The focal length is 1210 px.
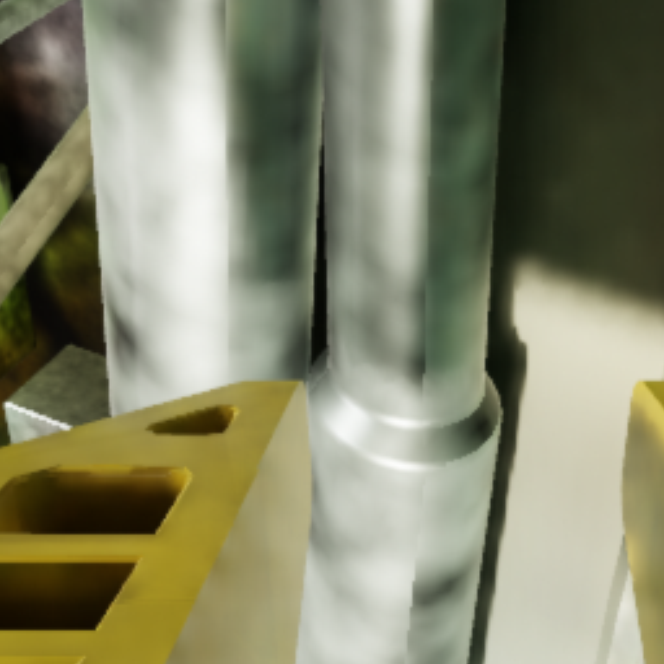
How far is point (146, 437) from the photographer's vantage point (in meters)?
0.084

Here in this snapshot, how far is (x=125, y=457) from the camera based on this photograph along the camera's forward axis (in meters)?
0.080

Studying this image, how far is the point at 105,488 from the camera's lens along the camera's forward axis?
79mm

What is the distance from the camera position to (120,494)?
79 mm

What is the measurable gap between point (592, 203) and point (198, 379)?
1.93 inches

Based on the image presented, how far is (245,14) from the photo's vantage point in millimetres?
114

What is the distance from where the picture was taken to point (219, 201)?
126 millimetres

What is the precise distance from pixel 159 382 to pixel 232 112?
0.037 meters

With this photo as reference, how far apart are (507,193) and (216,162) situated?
3.5 cm

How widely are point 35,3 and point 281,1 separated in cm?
29.2

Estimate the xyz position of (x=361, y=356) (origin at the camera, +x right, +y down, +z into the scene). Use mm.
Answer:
(3, 3, 133)

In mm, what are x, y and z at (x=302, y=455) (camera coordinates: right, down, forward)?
(-2, 10, 98)

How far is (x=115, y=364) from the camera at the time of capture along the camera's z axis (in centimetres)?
14.8

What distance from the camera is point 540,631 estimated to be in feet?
0.579
